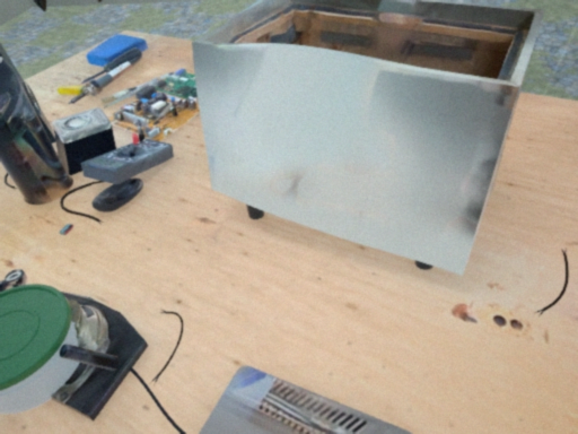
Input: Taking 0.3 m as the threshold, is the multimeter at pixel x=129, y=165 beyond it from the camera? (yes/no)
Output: Yes
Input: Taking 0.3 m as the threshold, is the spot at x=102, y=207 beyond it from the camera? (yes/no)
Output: Yes
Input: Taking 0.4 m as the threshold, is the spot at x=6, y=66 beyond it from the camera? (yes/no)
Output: Yes
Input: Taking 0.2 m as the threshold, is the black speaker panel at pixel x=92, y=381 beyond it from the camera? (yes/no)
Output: Yes
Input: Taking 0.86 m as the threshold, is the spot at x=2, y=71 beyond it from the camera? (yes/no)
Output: No
